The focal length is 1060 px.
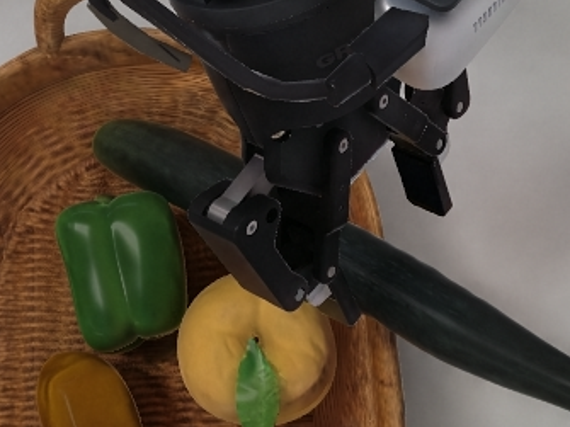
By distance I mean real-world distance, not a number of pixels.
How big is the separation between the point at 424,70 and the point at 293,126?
0.324ft

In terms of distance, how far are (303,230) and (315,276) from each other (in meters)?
0.019

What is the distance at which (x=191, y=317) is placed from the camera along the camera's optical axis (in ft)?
1.745

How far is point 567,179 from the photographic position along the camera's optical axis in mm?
610

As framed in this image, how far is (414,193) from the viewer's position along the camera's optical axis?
0.488m

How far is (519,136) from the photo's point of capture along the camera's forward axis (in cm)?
61.9

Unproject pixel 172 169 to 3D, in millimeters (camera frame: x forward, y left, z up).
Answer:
(553, 58, 23)

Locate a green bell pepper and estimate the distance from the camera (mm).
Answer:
(116, 276), 540 mm

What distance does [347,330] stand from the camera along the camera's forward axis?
22.27 inches

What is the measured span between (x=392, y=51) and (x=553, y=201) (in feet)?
1.213

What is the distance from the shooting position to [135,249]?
539 mm

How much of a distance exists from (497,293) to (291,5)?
30.9 centimetres

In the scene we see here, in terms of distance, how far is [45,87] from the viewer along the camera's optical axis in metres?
0.595

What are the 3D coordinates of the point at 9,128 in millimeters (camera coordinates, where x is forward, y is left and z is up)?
(602, 156, 48)

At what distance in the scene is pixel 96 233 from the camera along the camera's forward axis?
1.777 ft

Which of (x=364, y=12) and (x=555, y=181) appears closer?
(x=364, y=12)
